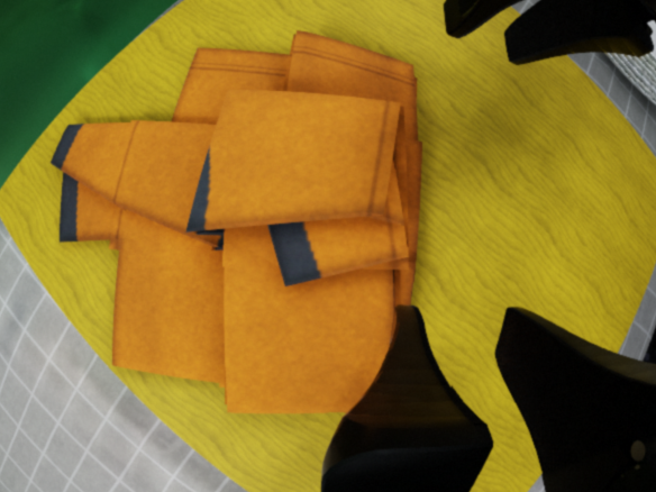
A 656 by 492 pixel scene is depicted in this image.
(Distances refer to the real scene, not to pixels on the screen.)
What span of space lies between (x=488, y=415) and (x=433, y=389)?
0.174m

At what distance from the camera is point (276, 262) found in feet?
0.532

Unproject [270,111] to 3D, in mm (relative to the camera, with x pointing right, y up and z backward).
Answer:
(-27, 62, -159)

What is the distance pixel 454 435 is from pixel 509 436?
0.675 feet

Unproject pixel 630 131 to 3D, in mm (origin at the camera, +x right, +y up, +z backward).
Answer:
(277, 104, -241)

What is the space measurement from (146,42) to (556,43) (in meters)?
0.261

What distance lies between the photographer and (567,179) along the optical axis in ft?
0.739

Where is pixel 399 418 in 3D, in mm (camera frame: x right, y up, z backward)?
(11, -27, -52)

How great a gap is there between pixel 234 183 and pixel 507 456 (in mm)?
234

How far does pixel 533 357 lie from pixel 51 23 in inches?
16.20

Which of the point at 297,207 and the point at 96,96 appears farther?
the point at 96,96

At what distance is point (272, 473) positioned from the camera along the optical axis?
0.601 ft

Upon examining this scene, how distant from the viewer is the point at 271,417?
0.188 metres

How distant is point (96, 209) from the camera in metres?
0.192

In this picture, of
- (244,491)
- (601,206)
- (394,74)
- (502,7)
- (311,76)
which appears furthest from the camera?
(244,491)

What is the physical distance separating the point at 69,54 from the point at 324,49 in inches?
10.85

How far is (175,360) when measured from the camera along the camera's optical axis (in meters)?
0.181

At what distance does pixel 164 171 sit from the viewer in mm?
191

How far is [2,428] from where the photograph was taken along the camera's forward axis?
236 mm

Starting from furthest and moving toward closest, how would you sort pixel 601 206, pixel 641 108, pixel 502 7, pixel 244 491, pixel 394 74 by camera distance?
pixel 641 108 > pixel 244 491 > pixel 601 206 > pixel 394 74 > pixel 502 7

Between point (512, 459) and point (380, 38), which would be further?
point (380, 38)

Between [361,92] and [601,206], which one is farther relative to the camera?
[601,206]

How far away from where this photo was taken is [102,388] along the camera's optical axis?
255 mm
